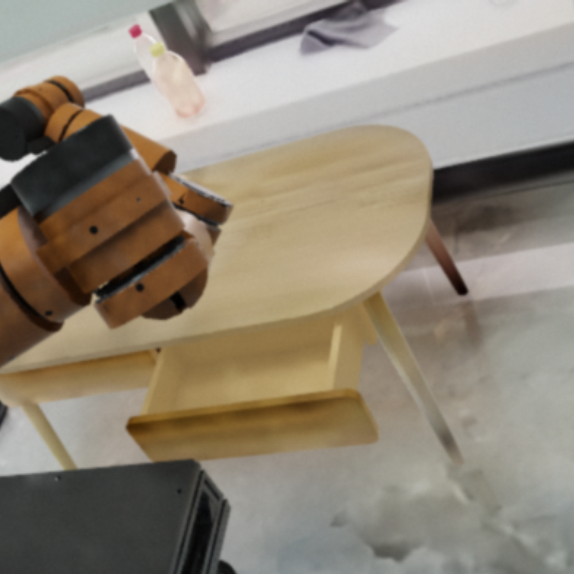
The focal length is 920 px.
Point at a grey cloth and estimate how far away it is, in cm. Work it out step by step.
Location: (376, 21)
Endpoints: (302, 37), (398, 23)
Size in the image = √((398 − 302)² + (37 − 23)²) = 97 px
Real size ≈ 23.5 cm
Depth = focal length × real size / size in the image = 920 × 23.5 / 97 = 222.9 cm
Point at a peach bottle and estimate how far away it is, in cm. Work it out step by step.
Location: (168, 73)
Endpoints: (153, 45), (197, 113)
Size in the image = √((197 − 153)² + (113 − 45)²) = 81 px
Real size ≈ 20.0 cm
Depth = focal length × real size / size in the image = 920 × 20.0 / 81 = 227.2 cm
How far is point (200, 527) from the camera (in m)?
1.465
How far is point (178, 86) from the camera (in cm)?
221.9
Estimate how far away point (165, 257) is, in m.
0.864
